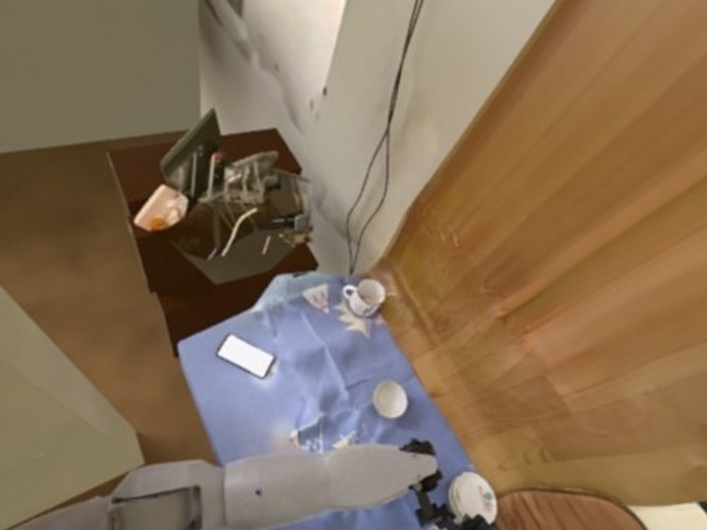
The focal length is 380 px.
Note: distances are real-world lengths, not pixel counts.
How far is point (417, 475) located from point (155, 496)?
15.36 inches

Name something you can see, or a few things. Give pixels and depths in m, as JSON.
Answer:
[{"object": "phone", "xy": [239, 355], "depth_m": 0.906}, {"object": "white mug", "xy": [377, 289], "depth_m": 1.106}, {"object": "white bowl", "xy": [391, 395], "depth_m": 0.973}, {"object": "white floral plate", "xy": [480, 495], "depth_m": 0.906}]

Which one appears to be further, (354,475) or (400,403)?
(400,403)

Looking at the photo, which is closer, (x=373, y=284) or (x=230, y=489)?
(x=230, y=489)

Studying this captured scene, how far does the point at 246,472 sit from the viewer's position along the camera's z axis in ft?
1.746

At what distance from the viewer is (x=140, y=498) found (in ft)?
1.589

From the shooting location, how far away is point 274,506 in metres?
0.514

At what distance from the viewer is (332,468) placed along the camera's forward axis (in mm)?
560

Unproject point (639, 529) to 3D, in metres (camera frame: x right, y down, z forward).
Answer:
(0.527, 0.495, 0.721)

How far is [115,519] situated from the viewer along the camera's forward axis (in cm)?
44.2

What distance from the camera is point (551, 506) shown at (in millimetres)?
860

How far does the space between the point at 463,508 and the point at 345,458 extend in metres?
0.483

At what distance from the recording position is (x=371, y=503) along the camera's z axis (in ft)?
1.780

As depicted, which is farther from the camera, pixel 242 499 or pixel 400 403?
pixel 400 403

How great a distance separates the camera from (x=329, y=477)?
0.553m

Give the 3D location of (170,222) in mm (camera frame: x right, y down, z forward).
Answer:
(-518, -118, 1019)

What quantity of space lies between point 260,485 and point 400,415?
1.573 feet

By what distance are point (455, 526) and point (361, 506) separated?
32.4 cm
